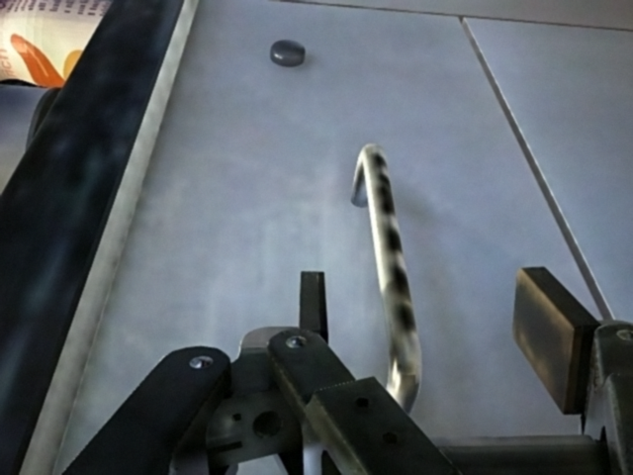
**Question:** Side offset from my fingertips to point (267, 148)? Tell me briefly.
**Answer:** Roughly 4.8 cm left.

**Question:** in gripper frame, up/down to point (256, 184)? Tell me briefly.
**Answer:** Moving 1.3 cm up aligns it.

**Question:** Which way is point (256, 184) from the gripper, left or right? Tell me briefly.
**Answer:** Looks like left.

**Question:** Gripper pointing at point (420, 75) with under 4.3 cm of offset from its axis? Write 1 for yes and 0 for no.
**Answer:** 0

